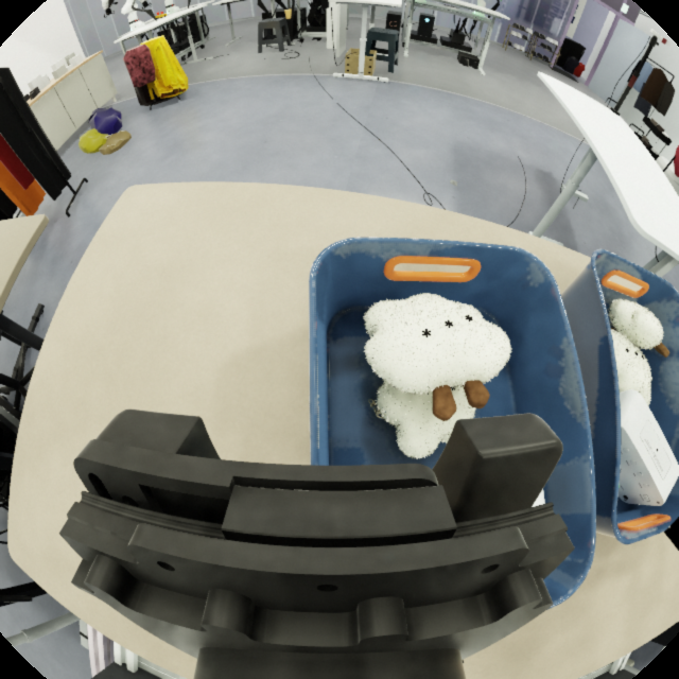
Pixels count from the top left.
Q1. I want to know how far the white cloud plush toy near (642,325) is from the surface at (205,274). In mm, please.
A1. 494 mm

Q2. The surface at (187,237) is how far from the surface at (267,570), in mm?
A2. 387 mm

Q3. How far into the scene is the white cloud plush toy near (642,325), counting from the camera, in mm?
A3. 224 mm

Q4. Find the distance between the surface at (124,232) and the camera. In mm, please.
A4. 341 mm

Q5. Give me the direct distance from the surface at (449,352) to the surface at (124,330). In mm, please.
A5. 326 mm

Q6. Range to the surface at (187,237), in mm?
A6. 334 mm

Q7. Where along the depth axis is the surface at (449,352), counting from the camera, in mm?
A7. 186 mm

